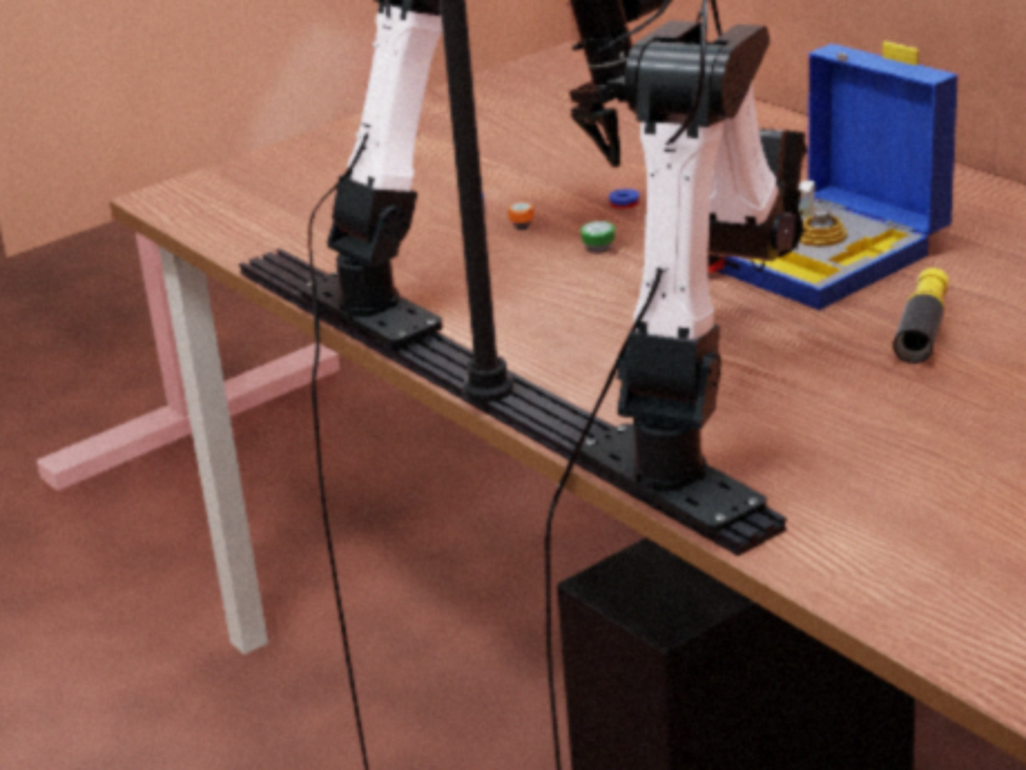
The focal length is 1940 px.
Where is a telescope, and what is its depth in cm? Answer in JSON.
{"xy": [915, 347], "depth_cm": 201.9}
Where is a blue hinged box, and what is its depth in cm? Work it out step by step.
Position in the image: (853, 141)
Edges: (802, 303), (918, 58)
Size in the image = sqrt((918 - 802)**2 + (303 - 58)**2) = 271 px
Physical size ~ 31.1 cm
Depth = focal length * physical size / size in the image = 1940 * 31.1 / 271 = 222.6 cm
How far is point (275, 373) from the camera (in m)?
3.693
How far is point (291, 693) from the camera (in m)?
2.869
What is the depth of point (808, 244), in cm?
221.9
